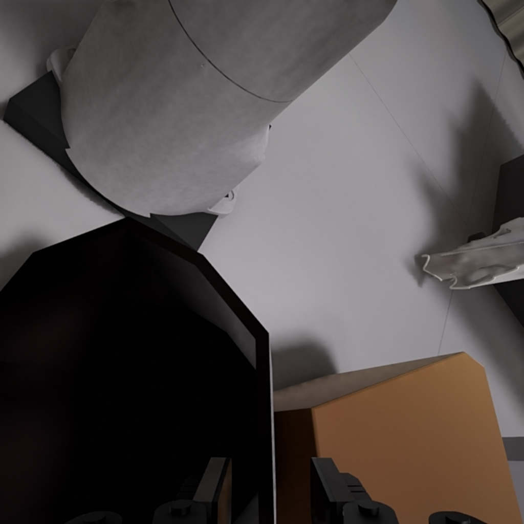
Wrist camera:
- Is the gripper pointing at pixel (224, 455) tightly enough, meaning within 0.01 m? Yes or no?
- no
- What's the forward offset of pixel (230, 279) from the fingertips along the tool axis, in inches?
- about 9.8 in
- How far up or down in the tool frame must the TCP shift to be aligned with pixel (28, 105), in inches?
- up 8.1 in
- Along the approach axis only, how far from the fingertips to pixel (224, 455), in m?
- about 0.093 m
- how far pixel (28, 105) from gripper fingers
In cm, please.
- about 29.7 cm
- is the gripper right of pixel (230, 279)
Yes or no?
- yes
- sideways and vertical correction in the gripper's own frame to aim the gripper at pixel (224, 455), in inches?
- left 0.9 in, down 0.6 in
